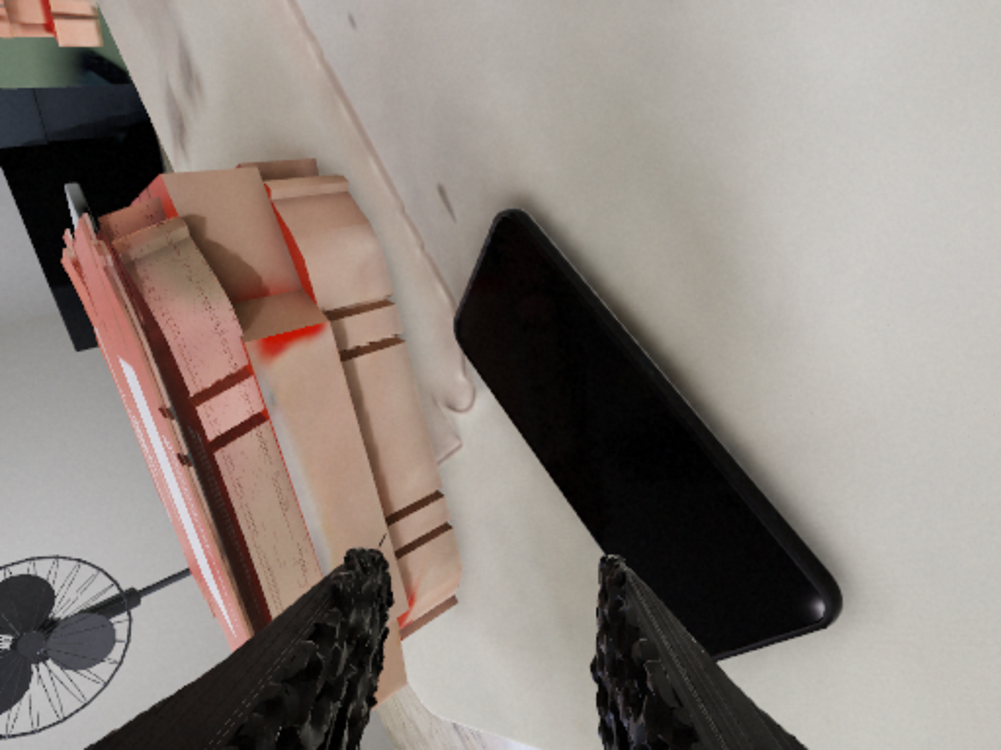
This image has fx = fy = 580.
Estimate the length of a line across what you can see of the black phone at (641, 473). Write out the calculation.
Actual size ≈ 16.3 cm
Edge pixels: (472, 271), (783, 641)
Apparent size = sqrt((783 - 472)^2 + (641 - 271)^2) = 483 px
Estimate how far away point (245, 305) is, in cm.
27.0
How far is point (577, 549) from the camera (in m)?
0.250
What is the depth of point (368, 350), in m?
0.305
